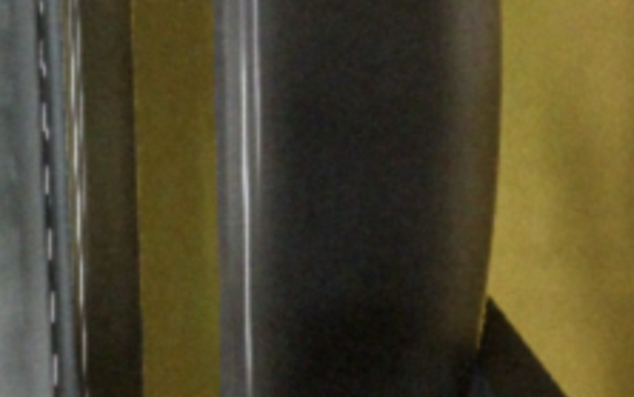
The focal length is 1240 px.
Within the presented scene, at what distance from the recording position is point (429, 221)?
107mm

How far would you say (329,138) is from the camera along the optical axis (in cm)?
10.3

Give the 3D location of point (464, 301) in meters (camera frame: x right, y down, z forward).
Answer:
(0.013, 0.009, 0.110)

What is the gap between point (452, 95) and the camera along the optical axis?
0.106 metres

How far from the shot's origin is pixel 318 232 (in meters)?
0.105

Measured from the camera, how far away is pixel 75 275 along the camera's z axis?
107 mm

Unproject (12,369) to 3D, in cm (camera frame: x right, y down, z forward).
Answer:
(-9.3, 5.3, 37.7)

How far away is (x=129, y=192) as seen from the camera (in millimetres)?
106

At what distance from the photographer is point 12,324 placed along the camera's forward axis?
0.374 m

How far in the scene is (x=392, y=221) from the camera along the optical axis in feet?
0.349

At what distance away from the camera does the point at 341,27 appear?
4.03 inches

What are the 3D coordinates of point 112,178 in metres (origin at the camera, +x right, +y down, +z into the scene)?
(-0.017, -0.002, 0.105)
